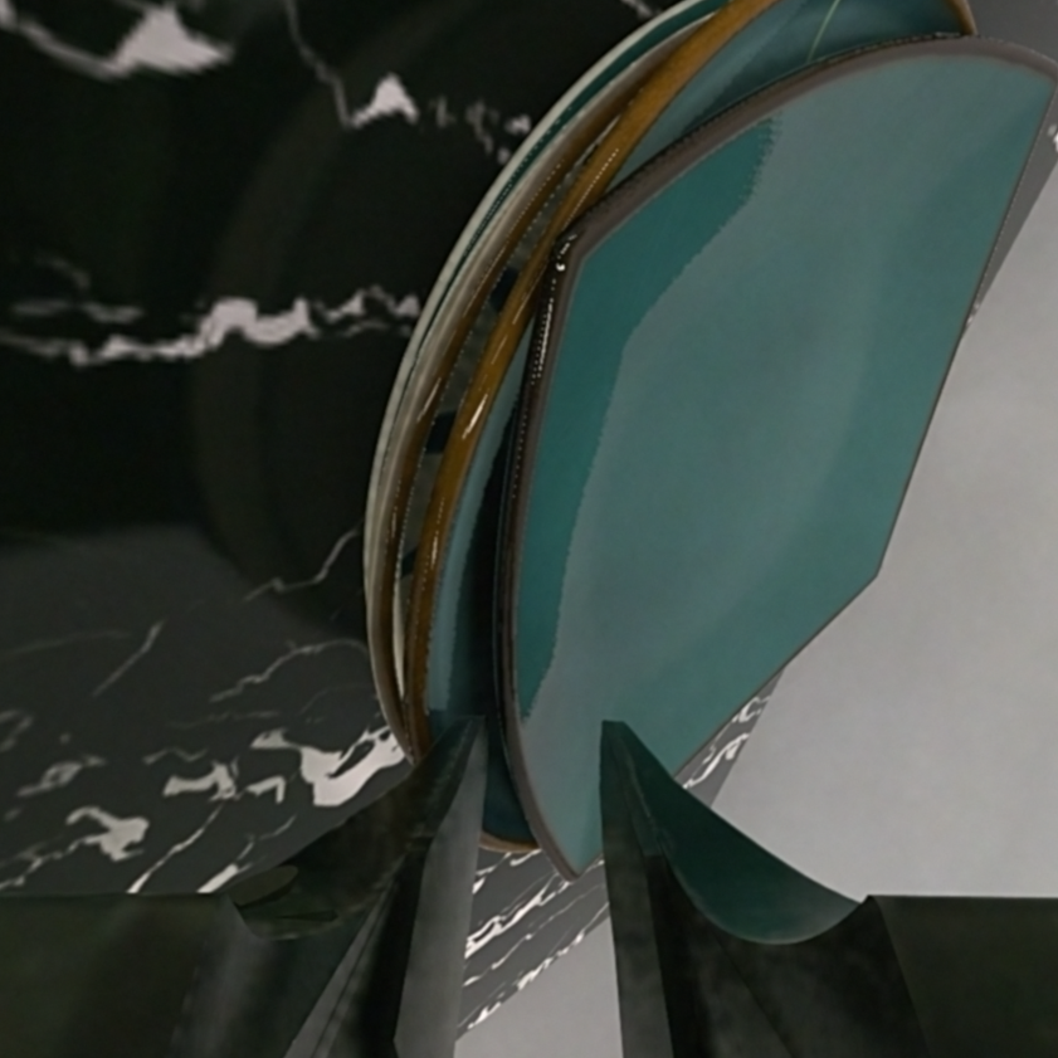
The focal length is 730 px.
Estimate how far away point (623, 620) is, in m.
0.182
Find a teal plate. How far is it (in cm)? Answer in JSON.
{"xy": [635, 472], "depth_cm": 15.3}
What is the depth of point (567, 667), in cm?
16.4
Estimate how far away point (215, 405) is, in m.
0.126
